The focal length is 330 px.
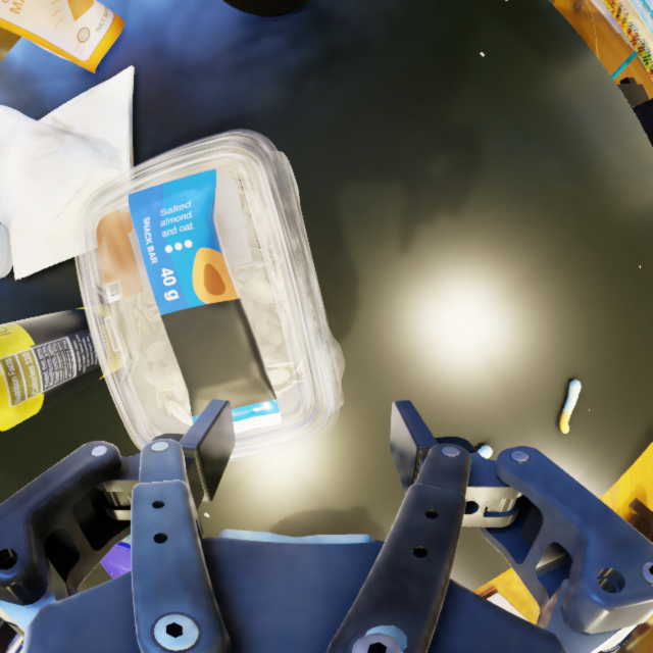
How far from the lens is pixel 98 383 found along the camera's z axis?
244 millimetres

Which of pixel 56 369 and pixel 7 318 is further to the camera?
pixel 7 318

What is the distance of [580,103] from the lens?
198mm

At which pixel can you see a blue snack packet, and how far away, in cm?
(206, 351), 15.1 cm

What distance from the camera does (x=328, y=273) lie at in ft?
0.751

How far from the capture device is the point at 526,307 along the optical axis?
0.232 meters

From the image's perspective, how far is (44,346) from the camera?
137mm

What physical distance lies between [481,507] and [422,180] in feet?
0.706

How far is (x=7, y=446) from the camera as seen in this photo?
26.2cm

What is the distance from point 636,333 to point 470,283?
221mm

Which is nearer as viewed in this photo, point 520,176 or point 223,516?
point 520,176

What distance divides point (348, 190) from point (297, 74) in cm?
10.8

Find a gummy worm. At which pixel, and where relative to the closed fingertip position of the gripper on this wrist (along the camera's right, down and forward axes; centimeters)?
(571, 394), offset (23.0, 2.6, 10.8)

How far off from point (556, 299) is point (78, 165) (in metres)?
0.417

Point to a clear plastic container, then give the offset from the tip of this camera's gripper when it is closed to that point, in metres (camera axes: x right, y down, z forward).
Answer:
[328, 425], offset (0.007, 0.019, 0.048)

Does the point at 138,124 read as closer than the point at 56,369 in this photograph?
No

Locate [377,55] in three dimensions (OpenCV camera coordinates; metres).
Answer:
(0.041, -0.218, 0.198)

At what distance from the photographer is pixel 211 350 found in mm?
151

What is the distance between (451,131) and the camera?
8.25 inches

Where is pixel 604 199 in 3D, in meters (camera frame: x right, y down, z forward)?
(0.263, -0.120, 0.214)
